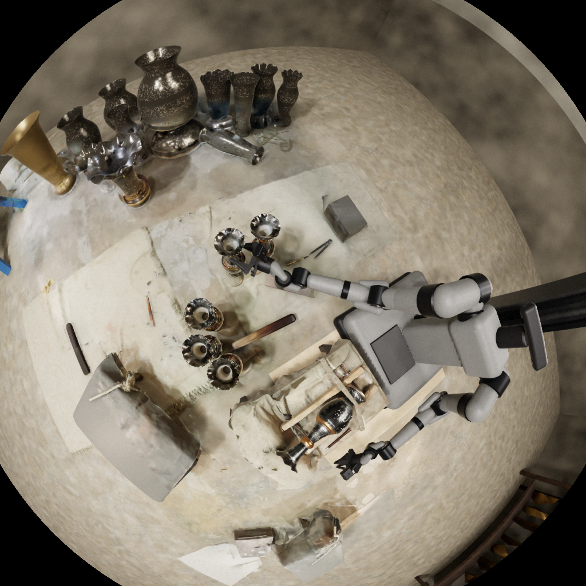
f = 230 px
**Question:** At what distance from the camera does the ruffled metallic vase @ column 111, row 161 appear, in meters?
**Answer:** 0.712 m

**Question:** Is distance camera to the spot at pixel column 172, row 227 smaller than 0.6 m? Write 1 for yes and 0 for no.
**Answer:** 0

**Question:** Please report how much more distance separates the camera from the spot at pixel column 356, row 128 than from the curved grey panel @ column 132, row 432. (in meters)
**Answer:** 0.773 m

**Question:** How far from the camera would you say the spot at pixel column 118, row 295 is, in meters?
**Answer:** 0.878 m

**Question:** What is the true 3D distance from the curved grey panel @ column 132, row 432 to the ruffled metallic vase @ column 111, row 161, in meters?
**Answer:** 1.116 m

